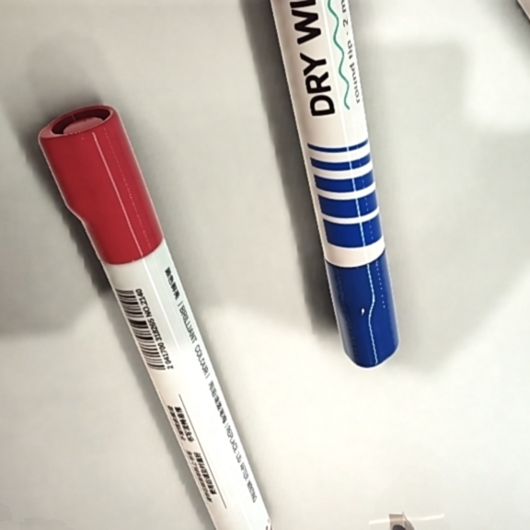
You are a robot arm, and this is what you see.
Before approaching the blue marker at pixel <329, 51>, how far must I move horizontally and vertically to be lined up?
Jog 0.8in right and 2.2in up.
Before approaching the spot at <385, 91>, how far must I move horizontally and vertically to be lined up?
Jog 1.4in right and 1.7in up.
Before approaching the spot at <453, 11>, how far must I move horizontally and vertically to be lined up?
Jog 2.0in right and 2.4in up.
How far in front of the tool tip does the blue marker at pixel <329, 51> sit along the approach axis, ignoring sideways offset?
About 2.9in, forward only.
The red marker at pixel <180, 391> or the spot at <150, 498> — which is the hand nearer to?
It's the red marker at pixel <180, 391> that's closer.
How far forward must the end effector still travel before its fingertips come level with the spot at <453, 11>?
Around 3.7in to go.
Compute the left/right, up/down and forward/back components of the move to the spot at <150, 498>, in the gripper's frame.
It's 1.1in left, 2.9in down and 3.8in forward in the gripper's frame.
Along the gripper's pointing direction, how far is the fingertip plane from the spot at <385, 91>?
About 3.7in along the axis.
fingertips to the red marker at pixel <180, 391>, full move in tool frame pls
Go 0.6in left, 1.0in down and 3.0in forward.
